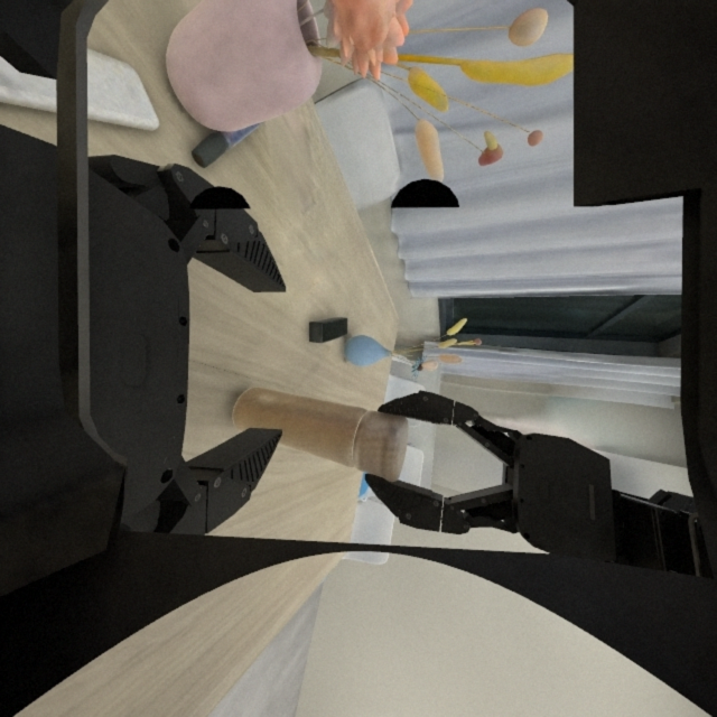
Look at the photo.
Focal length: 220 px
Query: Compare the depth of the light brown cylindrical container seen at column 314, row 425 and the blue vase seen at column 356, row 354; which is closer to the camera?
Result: The light brown cylindrical container, by the look of it.
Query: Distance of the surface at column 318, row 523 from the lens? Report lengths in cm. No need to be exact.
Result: It's roughly 59 centimetres from the lens.
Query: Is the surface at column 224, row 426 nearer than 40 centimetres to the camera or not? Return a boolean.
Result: True
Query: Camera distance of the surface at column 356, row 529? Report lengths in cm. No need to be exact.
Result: About 169 centimetres.
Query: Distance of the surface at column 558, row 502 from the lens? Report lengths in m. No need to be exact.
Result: Maybe 0.16 metres.
